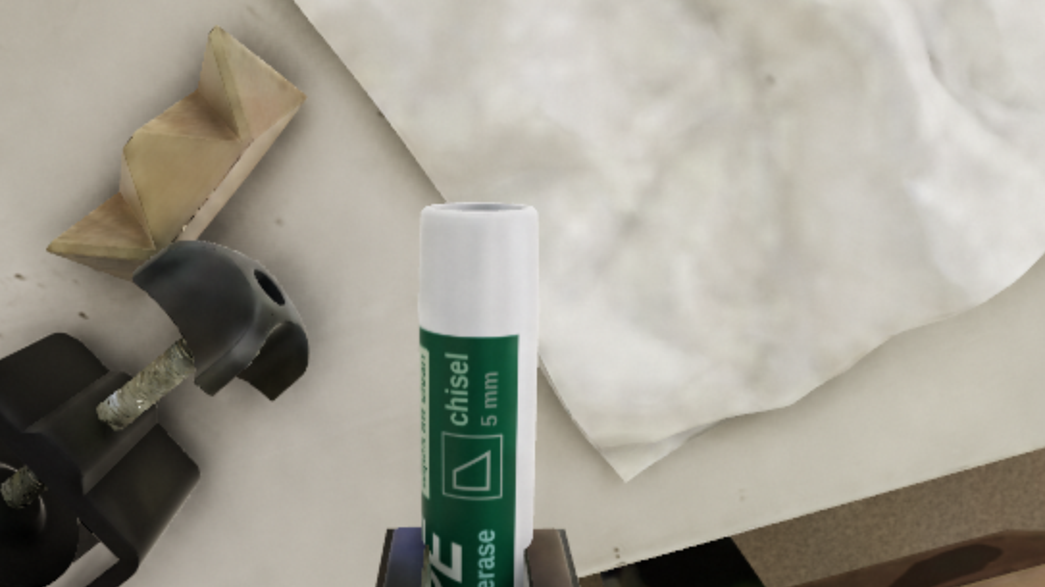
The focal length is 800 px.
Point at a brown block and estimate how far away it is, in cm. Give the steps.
Location: (195, 156)
Edges: (103, 271), (262, 59)
Size in pixels = √((262 - 103)² + (271 - 59)²) = 265 px
True size ≈ 6.2 cm
Distance = focal length · true size / size in pixels = 800 · 6.2 / 265 = 18.7 cm
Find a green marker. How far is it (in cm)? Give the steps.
Location: (468, 430)
Edges: (421, 500), (532, 500)
Size in pixels = 532 - 421 = 111 px
True size ≈ 1.7 cm
Distance = focal length · true size / size in pixels = 800 · 1.7 / 111 = 12.3 cm
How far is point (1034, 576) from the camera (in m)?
0.497
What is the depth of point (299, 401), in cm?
21.4
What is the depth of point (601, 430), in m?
0.205
